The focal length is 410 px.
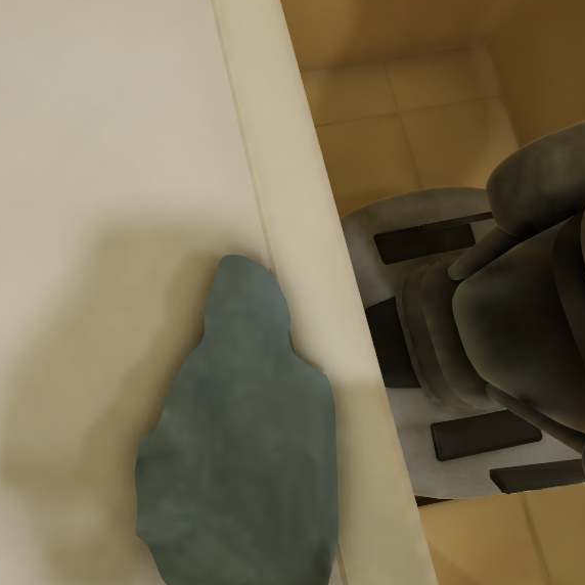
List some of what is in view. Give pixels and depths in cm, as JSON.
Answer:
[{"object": "cloth", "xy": [265, 424], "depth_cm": 13.6}]

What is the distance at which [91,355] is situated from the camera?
5.95 inches

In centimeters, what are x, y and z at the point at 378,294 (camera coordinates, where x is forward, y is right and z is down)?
(75.5, 14.1, -0.3)

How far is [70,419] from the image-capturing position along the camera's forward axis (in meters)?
0.147

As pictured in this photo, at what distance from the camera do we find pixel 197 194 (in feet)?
0.550

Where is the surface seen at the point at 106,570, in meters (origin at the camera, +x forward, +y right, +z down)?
(0.142, -0.067, 0.097)

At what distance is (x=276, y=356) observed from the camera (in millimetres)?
148

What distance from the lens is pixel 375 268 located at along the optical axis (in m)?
0.763

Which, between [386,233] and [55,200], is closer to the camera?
[55,200]

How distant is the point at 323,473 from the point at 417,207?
0.736 m

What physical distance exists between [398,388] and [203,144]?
638 mm

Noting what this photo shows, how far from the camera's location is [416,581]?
0.158m

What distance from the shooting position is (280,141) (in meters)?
0.176

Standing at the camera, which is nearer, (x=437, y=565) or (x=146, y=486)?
(x=146, y=486)

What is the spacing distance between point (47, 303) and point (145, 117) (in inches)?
3.58

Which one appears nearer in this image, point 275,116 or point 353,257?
point 275,116

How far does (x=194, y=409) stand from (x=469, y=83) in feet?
4.315

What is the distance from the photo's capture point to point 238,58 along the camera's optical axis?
0.587 feet
